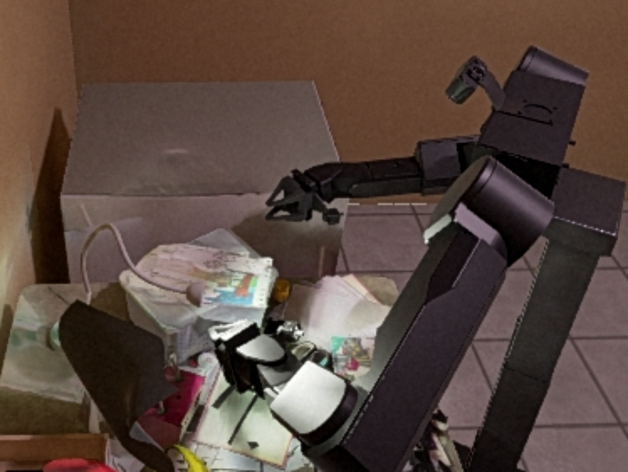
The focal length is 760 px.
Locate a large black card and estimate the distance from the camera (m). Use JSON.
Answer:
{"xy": [106, 356], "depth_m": 1.140}

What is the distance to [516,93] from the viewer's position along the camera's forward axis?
1.199m

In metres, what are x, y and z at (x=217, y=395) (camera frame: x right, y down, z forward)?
(-0.175, 0.283, 1.368)

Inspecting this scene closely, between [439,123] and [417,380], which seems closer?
[417,380]

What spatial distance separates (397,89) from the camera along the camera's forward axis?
2.901 m

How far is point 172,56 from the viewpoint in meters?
2.655

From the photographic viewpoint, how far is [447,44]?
2.812m

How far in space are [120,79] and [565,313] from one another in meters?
1.921

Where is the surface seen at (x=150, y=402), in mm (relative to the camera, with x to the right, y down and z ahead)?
(-220, 222, 1014)

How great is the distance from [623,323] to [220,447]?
1.975 m

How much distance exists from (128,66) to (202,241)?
1.356 meters

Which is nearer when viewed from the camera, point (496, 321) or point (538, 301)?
point (538, 301)

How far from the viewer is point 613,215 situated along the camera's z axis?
1.174m

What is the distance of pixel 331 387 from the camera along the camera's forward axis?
862mm

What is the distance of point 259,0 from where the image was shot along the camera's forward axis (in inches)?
101.51

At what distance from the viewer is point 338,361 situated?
1.450 meters

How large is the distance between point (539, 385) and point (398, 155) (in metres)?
1.833

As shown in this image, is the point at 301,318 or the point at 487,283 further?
the point at 301,318
